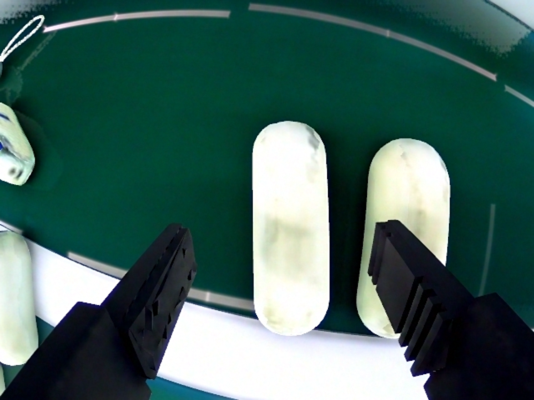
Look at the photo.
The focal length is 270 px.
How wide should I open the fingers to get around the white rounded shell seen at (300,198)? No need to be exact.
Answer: Around 3 centimeters
